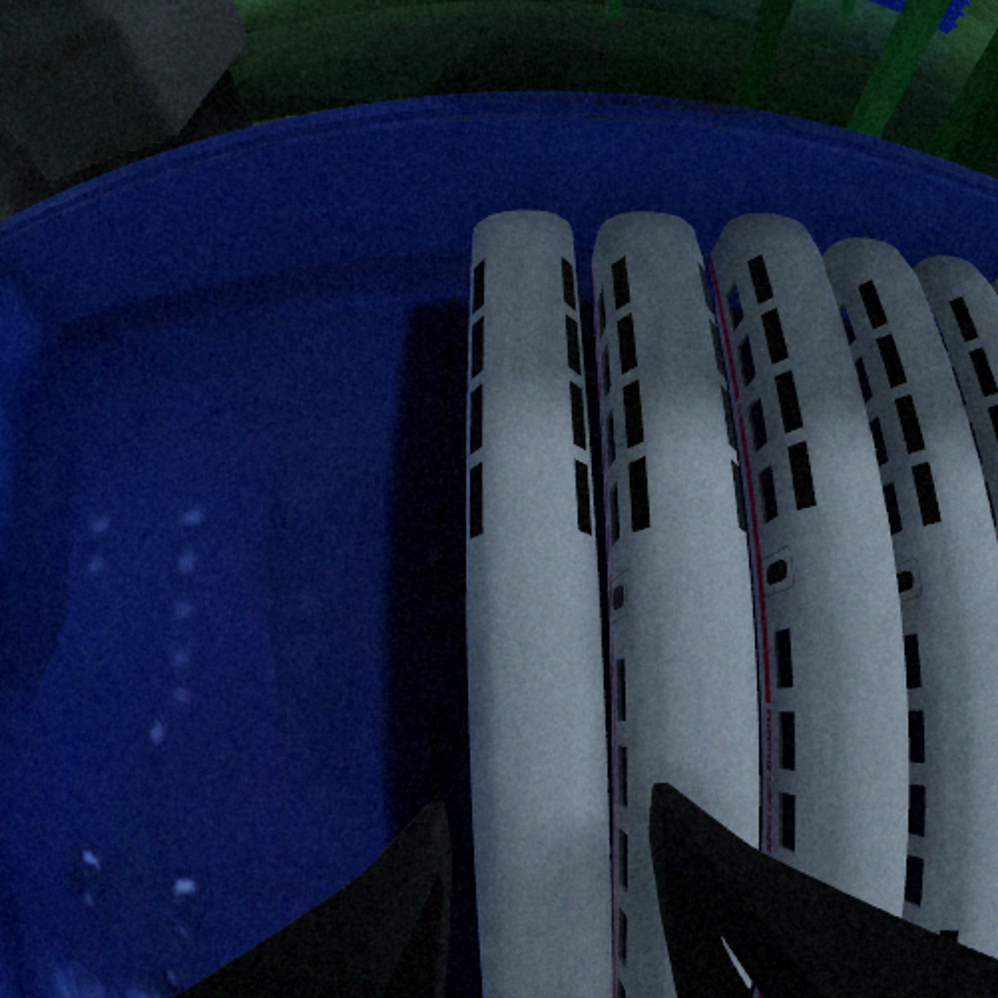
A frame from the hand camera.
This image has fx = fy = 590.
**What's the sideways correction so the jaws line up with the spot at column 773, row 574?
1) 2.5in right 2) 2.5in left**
1) 2.5in right

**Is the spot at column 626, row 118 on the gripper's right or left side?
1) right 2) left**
1) right

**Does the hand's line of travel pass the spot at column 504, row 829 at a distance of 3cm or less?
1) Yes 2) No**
1) Yes

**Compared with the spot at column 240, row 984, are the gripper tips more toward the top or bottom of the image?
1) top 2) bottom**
1) top

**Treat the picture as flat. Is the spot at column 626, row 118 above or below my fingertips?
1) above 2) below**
1) above

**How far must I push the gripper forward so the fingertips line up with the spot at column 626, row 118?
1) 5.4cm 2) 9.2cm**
2) 9.2cm

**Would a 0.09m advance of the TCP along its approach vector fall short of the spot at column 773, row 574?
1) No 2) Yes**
1) No

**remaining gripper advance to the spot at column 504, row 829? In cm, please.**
0.6cm

